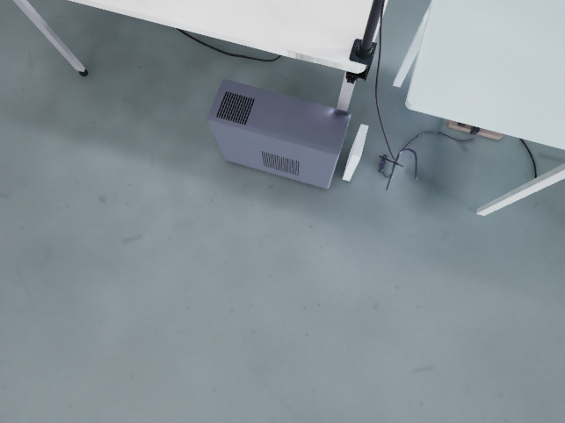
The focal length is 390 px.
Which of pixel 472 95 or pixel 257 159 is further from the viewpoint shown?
pixel 257 159

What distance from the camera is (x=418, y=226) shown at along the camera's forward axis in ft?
5.668

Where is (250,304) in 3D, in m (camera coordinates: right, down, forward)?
(-0.135, 0.397, 1.661)

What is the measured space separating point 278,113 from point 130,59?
1.023 metres

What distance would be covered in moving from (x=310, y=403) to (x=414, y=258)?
0.738 meters

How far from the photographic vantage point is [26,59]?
1.969 m

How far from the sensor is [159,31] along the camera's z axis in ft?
6.546

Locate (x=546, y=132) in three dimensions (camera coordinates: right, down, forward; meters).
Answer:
(0.699, -0.211, 1.022)

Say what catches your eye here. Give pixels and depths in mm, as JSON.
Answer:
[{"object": "white rectangular block", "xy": [359, 144], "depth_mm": 1505}, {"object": "computer", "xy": [298, 125], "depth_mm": 1400}, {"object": "side table", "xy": [518, 17], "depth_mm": 1107}]

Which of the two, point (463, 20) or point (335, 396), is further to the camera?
point (335, 396)

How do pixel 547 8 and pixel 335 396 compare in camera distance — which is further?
pixel 335 396

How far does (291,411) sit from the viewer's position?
156.2 centimetres

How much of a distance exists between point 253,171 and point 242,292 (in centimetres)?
55.2

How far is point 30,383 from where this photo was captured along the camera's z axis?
1604 millimetres

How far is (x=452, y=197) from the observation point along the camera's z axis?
1.757 metres

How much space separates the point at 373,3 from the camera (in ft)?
2.951

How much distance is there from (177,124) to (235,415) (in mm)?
1313

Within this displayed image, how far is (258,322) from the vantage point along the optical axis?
164.4 centimetres
